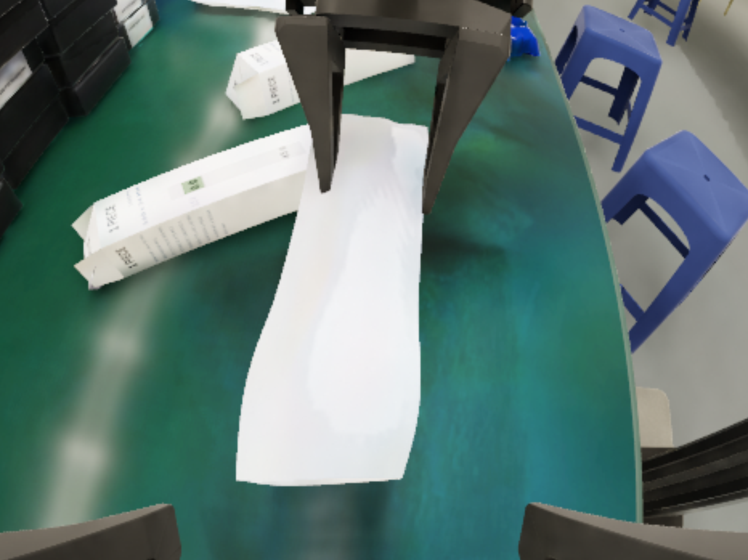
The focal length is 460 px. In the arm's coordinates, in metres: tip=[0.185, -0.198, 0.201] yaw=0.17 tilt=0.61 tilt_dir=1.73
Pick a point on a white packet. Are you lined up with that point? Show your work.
White packet: at (360, 339)
Going straight down, the gripper lands at: (344, 534)
Gap right in the picture ≈ 0.004 m
Gap up in the picture ≈ 0.060 m
Picture right, in the arm's axes = (cos(yaw), sin(yaw)) = (cos(0.17), sin(0.17)) = (0.986, 0.169)
Picture up, in the arm's axes = (-sin(yaw), cos(yaw)) = (-0.169, 0.986)
Move = gap right × picture right + gap up × picture up = 0.004 × (0.986, 0.169) + 0.060 × (-0.169, 0.986) = (-0.006, 0.060) m
Target = tip + move = (0.185, -0.198) + (-0.006, 0.060) = (0.179, -0.138) m
Distance to move = √((-0.006)² + 0.060²) = 0.060 m
Lined up (within 0.02 m)? 0.060 ≥ 0.02, so no
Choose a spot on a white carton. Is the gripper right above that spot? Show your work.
White carton: at (124, 251)
Going straight down, the gripper lands at: (344, 534)
Gap right in the picture ≈ -0.137 m
Gap up in the picture ≈ 0.154 m
Picture right, in the arm's axes = (cos(yaw), sin(yaw)) = (cos(0.17), sin(0.17)) = (0.986, 0.169)
Picture up, in the arm's axes = (-sin(yaw), cos(yaw)) = (-0.169, 0.986)
Move = gap right × picture right + gap up × picture up = -0.137 × (0.986, 0.169) + 0.154 × (-0.169, 0.986) = (-0.161, 0.129) m
Target = tip + move = (0.185, -0.198) + (-0.161, 0.129) = (0.024, -0.069) m
Distance to move = √((-0.161)² + 0.129²) = 0.206 m
Lined up (within 0.02 m)? 0.206 ≥ 0.02, so no
